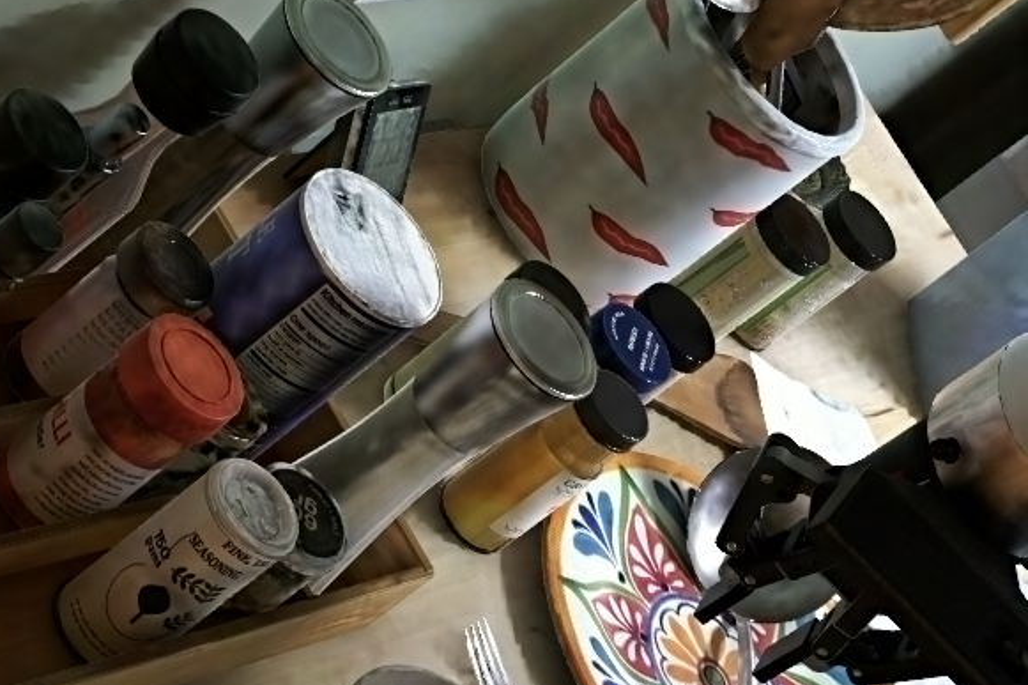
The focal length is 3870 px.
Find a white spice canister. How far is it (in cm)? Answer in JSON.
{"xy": [220, 517], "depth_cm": 164.7}
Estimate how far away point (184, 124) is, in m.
1.724
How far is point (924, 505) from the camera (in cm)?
165.6
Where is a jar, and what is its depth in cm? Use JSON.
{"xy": [94, 445], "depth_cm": 169.0}
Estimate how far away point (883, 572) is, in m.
1.631
